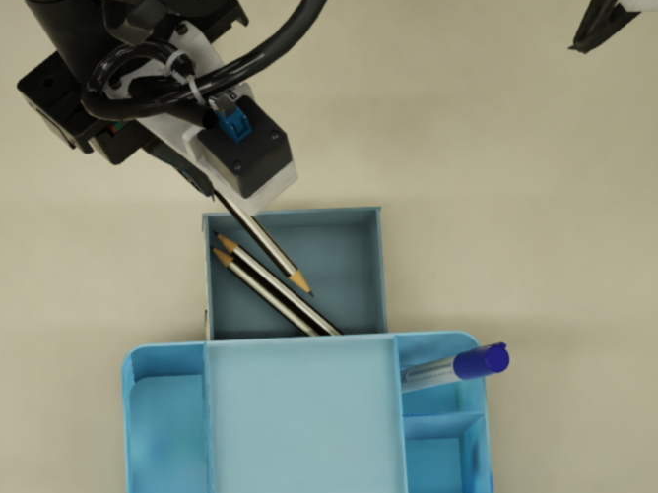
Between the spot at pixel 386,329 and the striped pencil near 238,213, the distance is 13.4cm.
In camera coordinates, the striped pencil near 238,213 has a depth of 100.8cm.
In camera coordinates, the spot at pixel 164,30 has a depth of 91.5cm.
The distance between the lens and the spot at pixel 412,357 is 115.7cm.
